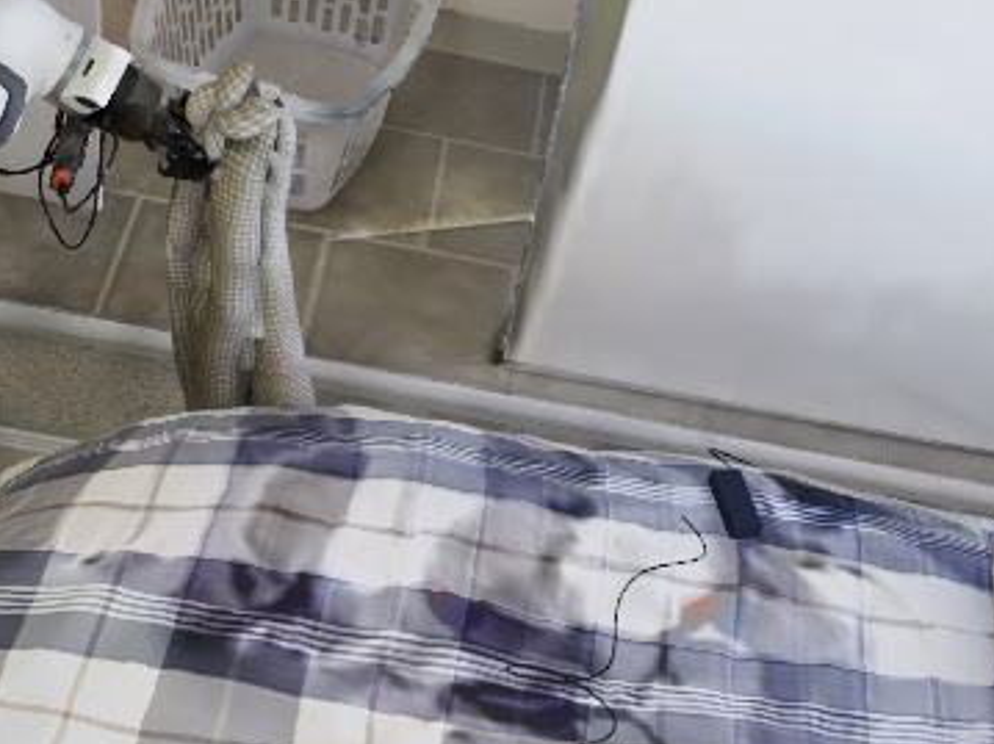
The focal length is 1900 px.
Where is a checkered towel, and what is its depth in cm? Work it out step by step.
Position in the image: (242, 217)
Edge pixels: (166, 242), (285, 234)
Size in pixels = √((285 − 166)² + (242 − 234)²) = 119 px
Physical size ≈ 14.0 cm
Depth = focal length × physical size / size in pixels = 1900 × 14.0 / 119 = 223.5 cm
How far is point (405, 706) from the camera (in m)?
2.05
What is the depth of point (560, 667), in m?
2.12
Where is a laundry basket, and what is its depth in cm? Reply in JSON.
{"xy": [325, 67], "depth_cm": 333.5}
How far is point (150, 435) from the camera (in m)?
2.30
